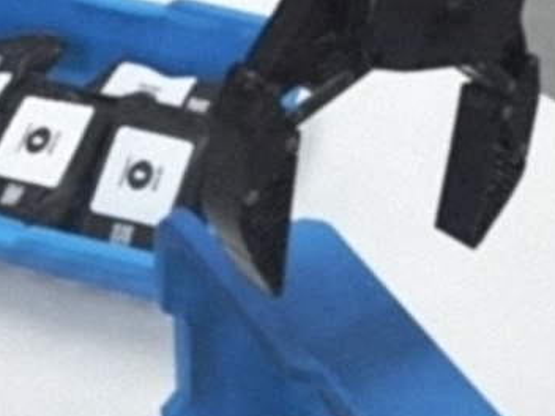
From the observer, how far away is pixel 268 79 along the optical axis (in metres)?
0.447

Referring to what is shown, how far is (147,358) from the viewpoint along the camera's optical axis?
0.805 metres

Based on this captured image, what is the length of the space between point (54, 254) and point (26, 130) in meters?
0.145

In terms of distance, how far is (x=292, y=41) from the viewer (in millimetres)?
446

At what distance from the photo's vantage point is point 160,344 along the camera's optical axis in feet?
2.662

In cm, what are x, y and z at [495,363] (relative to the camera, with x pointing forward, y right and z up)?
(78.8, 13.9, -9.9)

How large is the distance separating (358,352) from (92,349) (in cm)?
32.1

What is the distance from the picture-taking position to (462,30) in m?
0.470

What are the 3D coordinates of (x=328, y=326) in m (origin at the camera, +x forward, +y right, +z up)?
(0.539, 0.022, -0.051)

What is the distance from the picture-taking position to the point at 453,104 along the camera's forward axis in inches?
37.10

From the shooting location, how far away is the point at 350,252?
584 mm

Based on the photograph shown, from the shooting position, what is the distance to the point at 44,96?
89.8 centimetres

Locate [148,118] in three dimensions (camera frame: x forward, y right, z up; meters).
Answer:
(0.873, -0.089, 0.062)

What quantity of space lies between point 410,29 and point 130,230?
16.53 inches

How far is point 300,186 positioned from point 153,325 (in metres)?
0.153

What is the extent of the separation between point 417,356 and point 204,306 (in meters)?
0.130

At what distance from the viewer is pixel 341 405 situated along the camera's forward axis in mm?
496
